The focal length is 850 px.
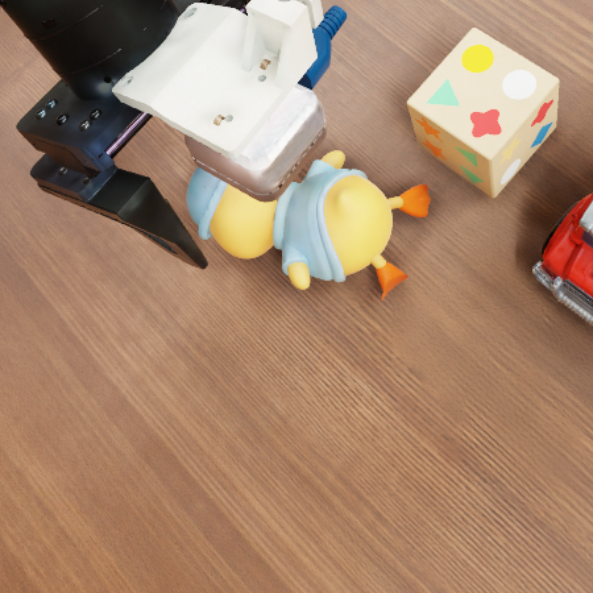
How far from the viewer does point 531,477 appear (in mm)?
384

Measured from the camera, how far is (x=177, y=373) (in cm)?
43.9

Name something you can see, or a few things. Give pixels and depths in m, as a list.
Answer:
- cream toy cube (481,140): 0.376 m

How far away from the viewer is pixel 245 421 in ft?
1.39

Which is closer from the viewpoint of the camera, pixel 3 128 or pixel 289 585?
pixel 289 585

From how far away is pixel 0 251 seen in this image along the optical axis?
19.08 inches

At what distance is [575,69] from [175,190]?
22.1 cm

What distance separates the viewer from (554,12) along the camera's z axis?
437 millimetres

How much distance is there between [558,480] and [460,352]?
0.229 feet

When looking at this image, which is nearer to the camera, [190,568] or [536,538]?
[536,538]

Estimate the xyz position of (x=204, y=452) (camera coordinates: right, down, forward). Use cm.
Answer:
(-4.5, 7.6, 42.4)

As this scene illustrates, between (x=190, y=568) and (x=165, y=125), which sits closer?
(x=190, y=568)

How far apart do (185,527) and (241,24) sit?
0.24m

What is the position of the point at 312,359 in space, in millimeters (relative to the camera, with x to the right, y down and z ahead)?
(8, 30, 423)

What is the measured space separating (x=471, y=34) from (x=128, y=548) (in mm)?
295

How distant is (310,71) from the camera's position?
308mm

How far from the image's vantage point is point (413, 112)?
15.55 inches

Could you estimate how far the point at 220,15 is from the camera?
1.042ft
